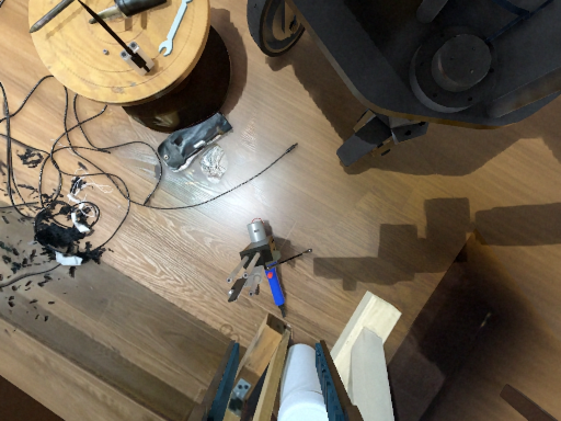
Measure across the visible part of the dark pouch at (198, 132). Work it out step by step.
Actual span ≈ 21.1 cm
Edge pixels: (164, 162), (222, 113)
Apparent span = √((222 - 164)² + (162 - 113)²) = 76 px
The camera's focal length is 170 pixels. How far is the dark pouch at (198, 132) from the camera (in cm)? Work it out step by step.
Depth = focal length × actual span / apparent span = 170 × 21.1 / 76 = 47.2 cm
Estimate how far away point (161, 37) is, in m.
0.325
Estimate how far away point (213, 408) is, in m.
0.081
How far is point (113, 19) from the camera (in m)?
0.326
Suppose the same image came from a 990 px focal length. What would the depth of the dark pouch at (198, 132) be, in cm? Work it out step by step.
Depth = focal length × actual span / apparent span = 990 × 21.1 / 76 = 274.9 cm
